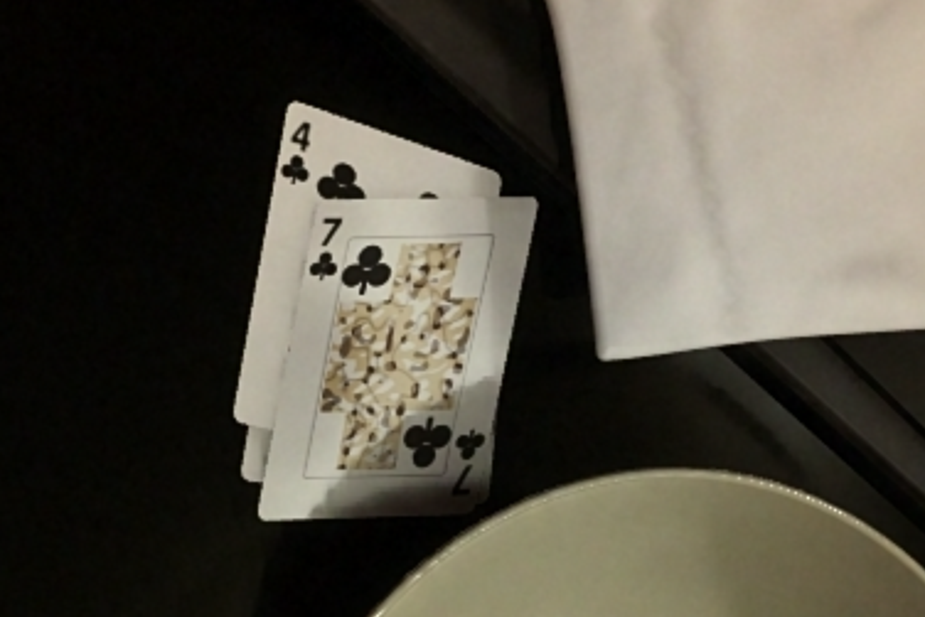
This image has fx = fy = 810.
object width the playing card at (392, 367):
5.5 centimetres.
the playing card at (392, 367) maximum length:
8.5 centimetres.
